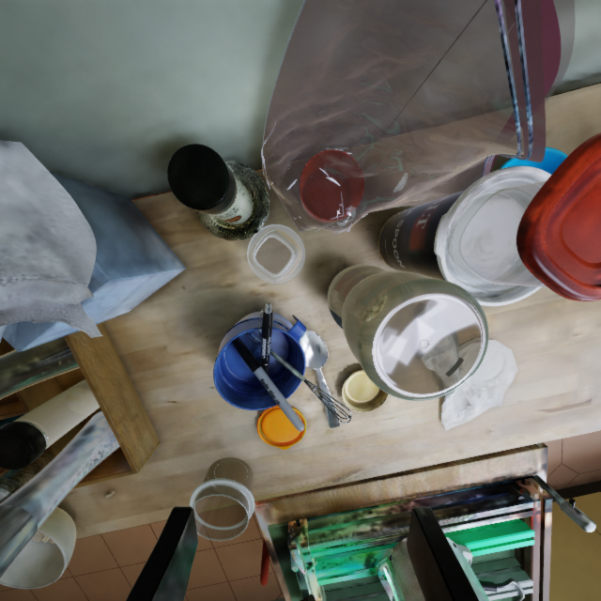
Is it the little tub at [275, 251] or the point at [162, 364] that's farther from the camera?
point at [162, 364]
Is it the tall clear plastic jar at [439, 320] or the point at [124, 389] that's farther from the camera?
point at [124, 389]
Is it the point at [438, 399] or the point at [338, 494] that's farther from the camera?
point at [338, 494]
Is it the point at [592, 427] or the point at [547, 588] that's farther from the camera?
point at [547, 588]
